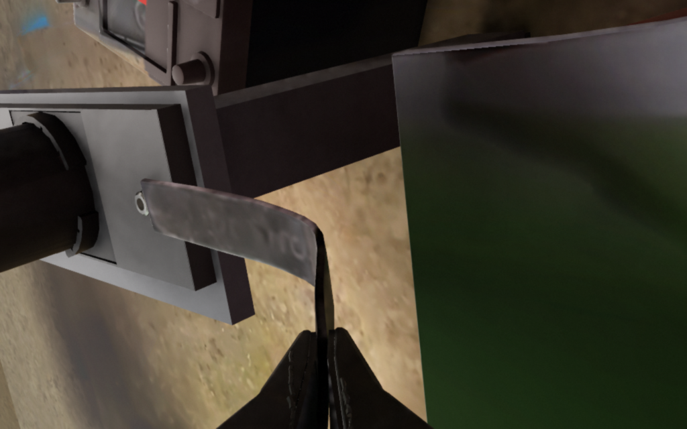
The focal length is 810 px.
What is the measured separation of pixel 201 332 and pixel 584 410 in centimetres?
86.2

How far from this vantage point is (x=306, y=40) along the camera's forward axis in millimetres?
588

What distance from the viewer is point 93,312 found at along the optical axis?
4.520 feet

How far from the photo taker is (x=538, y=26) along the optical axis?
597mm

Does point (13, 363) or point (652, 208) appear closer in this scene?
point (652, 208)

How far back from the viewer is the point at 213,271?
0.328 m

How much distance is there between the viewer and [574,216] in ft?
0.955

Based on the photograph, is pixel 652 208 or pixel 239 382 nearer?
pixel 652 208

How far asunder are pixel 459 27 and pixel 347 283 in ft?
1.027

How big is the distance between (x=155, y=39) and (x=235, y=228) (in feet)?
1.422

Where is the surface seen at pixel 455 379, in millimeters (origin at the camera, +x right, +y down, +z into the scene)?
(50, 73, 359)

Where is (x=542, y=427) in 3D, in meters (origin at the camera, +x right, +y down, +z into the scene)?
(0.081, 0.087, 0.330)

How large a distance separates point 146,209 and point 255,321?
704mm

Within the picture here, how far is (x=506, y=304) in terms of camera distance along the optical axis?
1.069 ft

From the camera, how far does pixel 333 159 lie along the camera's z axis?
1.567 feet

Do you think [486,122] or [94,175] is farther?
[94,175]

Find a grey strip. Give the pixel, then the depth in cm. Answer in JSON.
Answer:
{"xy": [280, 242], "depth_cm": 18.1}

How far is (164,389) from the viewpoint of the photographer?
4.153 feet
